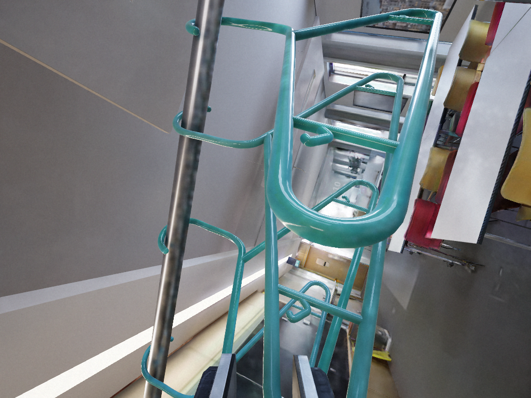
fingers -> the green coat hanger at <271, 280>: lateral, vertical, depth?
Answer: 0.004 m right, then 0.034 m up, then 0.031 m forward
Where is the clothes rack at <179, 194> left-right relative to the gripper fingers, and how far?
Answer: 0.098 m left
What lateral correction lines the TCP up with the spot at <321, 202>?
Answer: 0.078 m right
How far is the spot at <385, 13> from the end of the gripper fingers?
Answer: around 0.384 m
